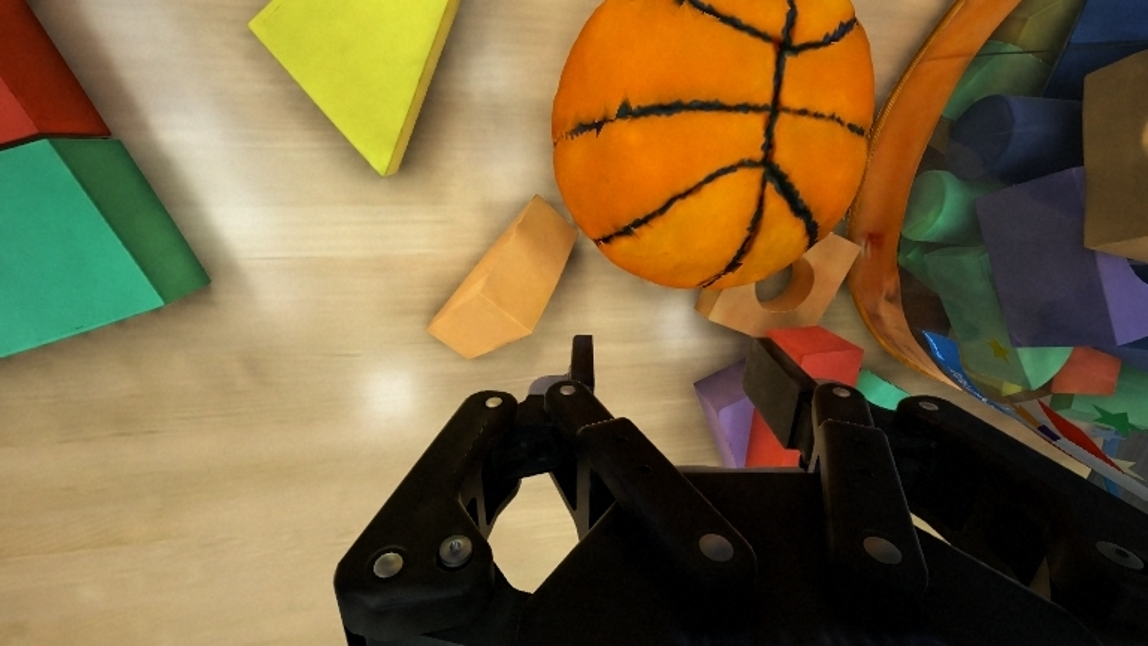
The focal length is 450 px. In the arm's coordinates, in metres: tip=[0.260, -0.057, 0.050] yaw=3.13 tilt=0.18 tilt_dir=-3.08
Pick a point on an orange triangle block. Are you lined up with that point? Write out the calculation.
Orange triangle block: at (468, 320)
Where the gripper would land: (596, 272)
Gap right in the image ≈ -0.077 m
Gap up in the image ≈ -0.015 m
Image right, in the arm's axes = (cos(yaw), sin(yaw)) = (cos(3.13), sin(3.13)) = (-1.000, 0.012)
Image up, in the arm's axes = (-sin(yaw), cos(yaw)) = (-0.012, -1.000)
Move = gap right × image right + gap up × image up = -0.077 × (-1.000, 0.012) + (-0.015) × (-0.012, -1.000) = (0.077, 0.014) m
Target = tip + move = (0.260, -0.057) + (0.077, 0.014) = (0.337, -0.043) m
Length of the move = √(0.077² + 0.014²) = 0.078 m
Lined up (within 0.02 m)? 0.078 ≥ 0.02, so no
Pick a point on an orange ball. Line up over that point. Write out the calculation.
Orange ball: at (748, 88)
Where the gripper would land: (596, 272)
Gap right in the image ≈ 0.026 m
Gap up in the image ≈ 0.089 m
Image right, in the arm's axes = (cos(yaw), sin(yaw)) = (cos(3.13), sin(3.13)) = (-1.000, 0.012)
Image up, in the arm's axes = (-sin(yaw), cos(yaw)) = (-0.012, -1.000)
Move = gap right × image right + gap up × image up = 0.026 × (-1.000, 0.012) + 0.089 × (-0.012, -1.000) = (-0.027, -0.089) m
Target = tip + move = (0.260, -0.057) + (-0.027, -0.089) = (0.233, -0.146) m
Length of the move = √((-0.027)² + (-0.089)²) = 0.093 m
Already lined up (within 0.02 m)? 0.093 ≥ 0.02, so no
